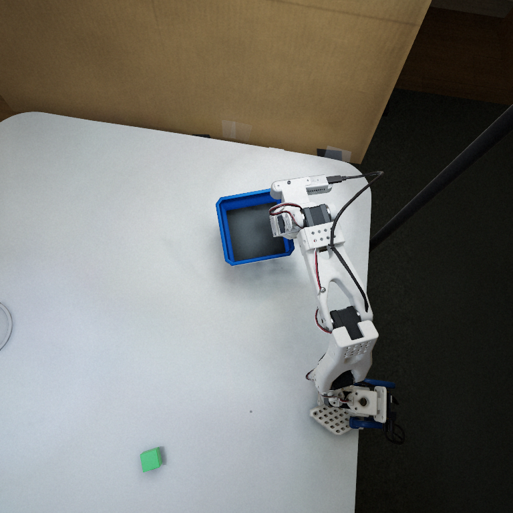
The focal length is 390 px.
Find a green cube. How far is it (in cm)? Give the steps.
Pixel: (148, 464)
Endpoints: (141, 462), (160, 456)
Apparent span = √((160 - 141)² + (462 - 456)²) = 20 px
Physical span ≈ 2.9 cm
Depth = focal length × physical span / apparent span = 390 × 2.9 / 20 = 56.5 cm
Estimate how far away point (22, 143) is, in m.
0.742
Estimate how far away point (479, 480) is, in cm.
130.5
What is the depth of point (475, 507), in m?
1.279
